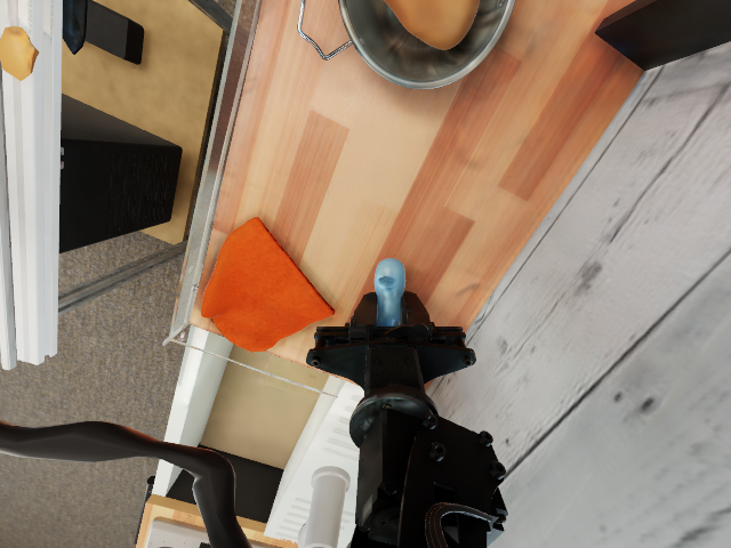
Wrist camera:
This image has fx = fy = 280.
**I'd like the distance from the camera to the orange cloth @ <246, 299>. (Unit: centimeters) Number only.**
25.5

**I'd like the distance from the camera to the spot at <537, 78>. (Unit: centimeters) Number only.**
18.4

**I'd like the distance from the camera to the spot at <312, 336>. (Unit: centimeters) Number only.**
27.5

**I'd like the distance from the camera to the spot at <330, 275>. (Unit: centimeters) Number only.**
24.9

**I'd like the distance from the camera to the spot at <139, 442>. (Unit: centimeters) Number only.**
6.3

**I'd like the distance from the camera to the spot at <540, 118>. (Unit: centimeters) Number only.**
19.3

